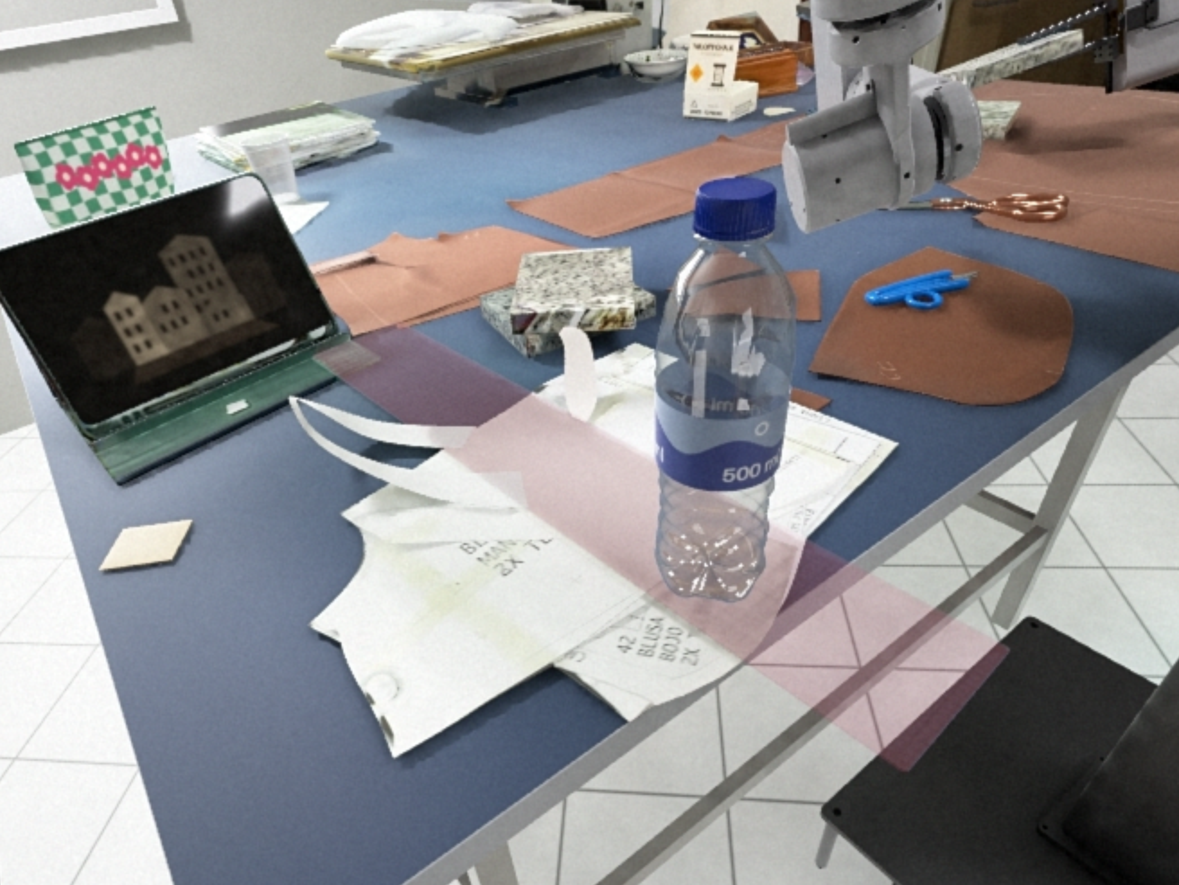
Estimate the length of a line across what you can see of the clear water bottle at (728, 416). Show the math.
Physical size ≈ 6.1 cm
Edge pixels: (654, 414), (787, 418)
Size in the image = sqrt((787 - 654)^2 + (418 - 414)^2) = 133 px
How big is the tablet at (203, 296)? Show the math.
Physical size ≈ 25.2 cm
Edge pixels: (41, 375), (300, 250)
Size in the image = sqrt((300 - 41)^2 + (375 - 250)^2) = 288 px
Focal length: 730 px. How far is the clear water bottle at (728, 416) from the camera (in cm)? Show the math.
Distance = focal length * physical size / size in the image = 730 * 6.1 / 133 = 33.5 cm
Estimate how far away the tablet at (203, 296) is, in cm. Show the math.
Distance = focal length * physical size / size in the image = 730 * 25.2 / 288 = 63.9 cm
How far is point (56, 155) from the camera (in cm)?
101.1
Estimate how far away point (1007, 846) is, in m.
0.98
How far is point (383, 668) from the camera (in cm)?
40.1
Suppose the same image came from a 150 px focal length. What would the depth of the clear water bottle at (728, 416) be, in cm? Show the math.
Distance = focal length * physical size / size in the image = 150 * 6.1 / 133 = 6.9 cm
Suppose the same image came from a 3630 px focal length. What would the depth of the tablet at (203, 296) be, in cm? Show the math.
Distance = focal length * physical size / size in the image = 3630 * 25.2 / 288 = 317.6 cm
